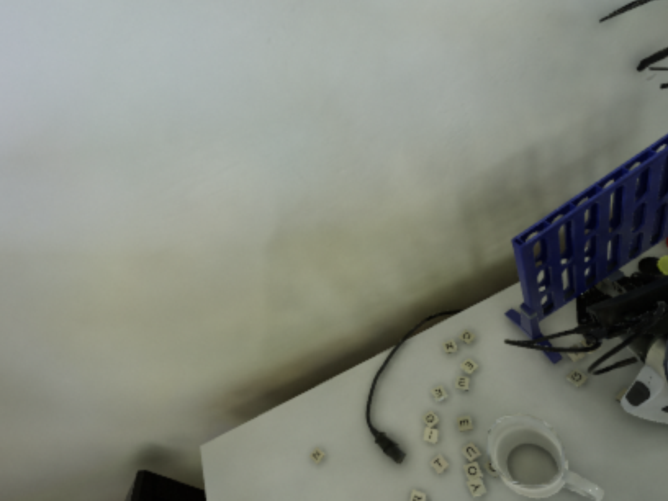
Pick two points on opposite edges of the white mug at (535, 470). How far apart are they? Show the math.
Real size ~ 8.0 cm
Endpoints: (512, 489), (564, 448)
Size in the image = sqrt((564 - 512)**2 + (489 - 448)**2) = 66 px
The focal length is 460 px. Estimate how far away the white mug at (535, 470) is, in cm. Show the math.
Depth = focal length * real size / size in the image = 460 * 8.0 / 66 = 55.8 cm
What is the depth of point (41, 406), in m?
0.816
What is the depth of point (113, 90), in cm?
46.2
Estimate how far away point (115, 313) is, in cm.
68.9
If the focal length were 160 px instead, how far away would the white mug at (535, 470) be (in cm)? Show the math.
Depth = focal length * real size / size in the image = 160 * 8.0 / 66 = 19.4 cm
